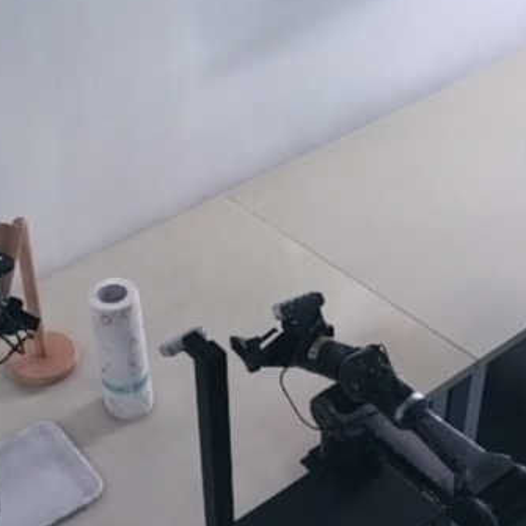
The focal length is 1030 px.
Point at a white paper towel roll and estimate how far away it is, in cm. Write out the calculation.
Pixel: (126, 338)
Edges: (97, 352), (145, 344)
Apparent size = √((145 - 97)² + (352 - 344)²) = 49 px
Physical size ≈ 8.0 cm
Distance from the camera = focal length · physical size / apparent size = 1030 · 8.0 / 49 = 168.2 cm
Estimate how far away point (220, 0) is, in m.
2.043
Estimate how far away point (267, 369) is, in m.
1.833
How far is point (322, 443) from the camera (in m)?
1.567
